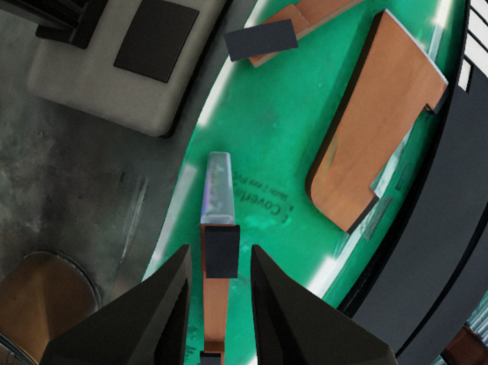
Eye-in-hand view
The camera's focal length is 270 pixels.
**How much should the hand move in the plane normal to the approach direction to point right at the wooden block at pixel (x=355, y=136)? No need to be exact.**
0.09 m right; 0.03 m up

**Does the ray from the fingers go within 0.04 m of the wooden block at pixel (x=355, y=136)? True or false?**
False

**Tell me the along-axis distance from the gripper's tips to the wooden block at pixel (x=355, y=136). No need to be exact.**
~0.08 m

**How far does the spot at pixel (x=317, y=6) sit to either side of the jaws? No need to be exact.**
0.05 m right

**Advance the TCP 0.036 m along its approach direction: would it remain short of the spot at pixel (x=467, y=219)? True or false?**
True

